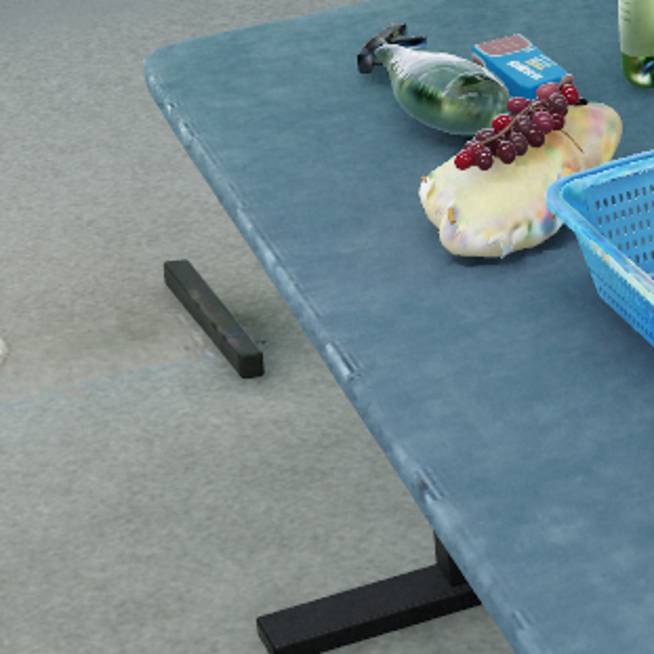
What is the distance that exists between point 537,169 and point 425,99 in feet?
0.719

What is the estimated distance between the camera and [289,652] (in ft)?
9.614

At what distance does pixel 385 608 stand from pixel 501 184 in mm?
873

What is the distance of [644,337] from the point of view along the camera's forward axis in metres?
2.081

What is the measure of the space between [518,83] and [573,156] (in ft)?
0.735

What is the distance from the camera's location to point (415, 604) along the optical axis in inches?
116.89

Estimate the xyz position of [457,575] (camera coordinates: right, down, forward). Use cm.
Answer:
(15.5, 29.5, 298.1)

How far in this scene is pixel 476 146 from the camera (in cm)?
221.5

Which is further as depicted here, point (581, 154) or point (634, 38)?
point (634, 38)

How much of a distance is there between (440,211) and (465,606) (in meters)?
0.859

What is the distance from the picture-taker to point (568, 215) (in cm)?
207.7

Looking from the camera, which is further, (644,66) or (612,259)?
(644,66)

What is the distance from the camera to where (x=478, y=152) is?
7.263ft

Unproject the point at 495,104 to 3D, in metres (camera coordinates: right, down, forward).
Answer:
(0.161, -0.214, 2.403)

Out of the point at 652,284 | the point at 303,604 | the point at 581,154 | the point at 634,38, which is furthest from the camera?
the point at 303,604

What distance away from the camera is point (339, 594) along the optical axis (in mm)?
3000

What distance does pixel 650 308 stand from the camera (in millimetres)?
2019
